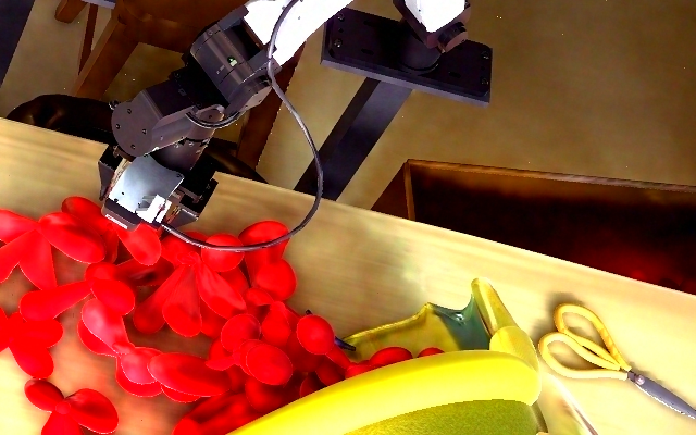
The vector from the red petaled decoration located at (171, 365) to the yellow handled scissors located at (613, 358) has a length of 0.6 m.
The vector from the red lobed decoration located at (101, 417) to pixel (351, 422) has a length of 0.3 m.
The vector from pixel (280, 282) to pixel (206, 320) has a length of 0.1 m.
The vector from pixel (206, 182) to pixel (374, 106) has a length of 0.4 m.
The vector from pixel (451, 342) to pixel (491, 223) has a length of 0.7 m.
